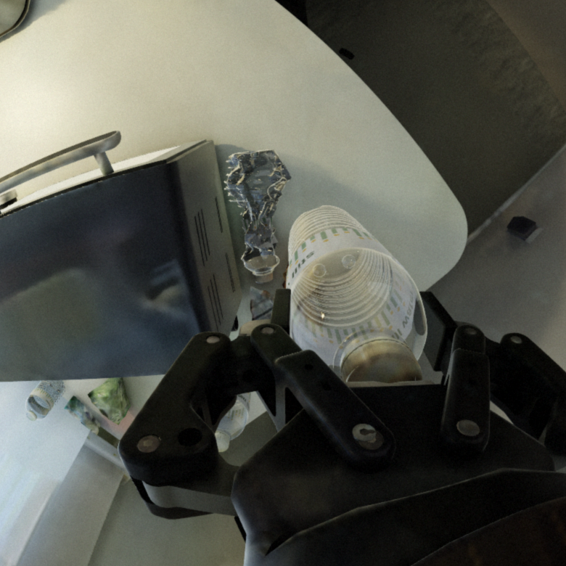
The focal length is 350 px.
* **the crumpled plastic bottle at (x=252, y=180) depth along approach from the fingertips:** 0.269 metres
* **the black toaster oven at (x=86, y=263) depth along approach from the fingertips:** 0.126 metres
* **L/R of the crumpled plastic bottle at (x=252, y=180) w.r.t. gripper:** left
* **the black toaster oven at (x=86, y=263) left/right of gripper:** left
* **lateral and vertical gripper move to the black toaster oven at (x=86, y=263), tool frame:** left by 0.224 metres, down by 0.018 metres
